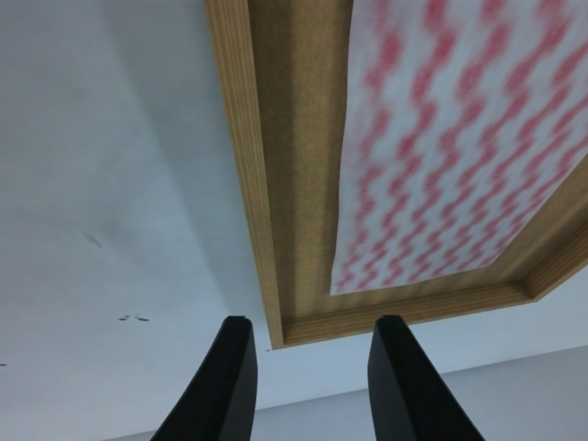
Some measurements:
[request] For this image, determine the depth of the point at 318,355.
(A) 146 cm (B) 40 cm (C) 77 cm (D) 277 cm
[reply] B
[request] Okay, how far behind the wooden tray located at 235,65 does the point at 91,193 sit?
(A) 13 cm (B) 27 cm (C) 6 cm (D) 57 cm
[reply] C
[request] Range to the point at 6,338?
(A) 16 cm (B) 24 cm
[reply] B
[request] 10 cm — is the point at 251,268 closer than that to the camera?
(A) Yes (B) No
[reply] B
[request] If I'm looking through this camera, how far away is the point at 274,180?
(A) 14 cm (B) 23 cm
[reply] A
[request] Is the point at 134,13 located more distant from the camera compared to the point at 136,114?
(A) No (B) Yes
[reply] A
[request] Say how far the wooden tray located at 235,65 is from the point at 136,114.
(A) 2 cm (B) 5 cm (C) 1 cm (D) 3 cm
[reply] B
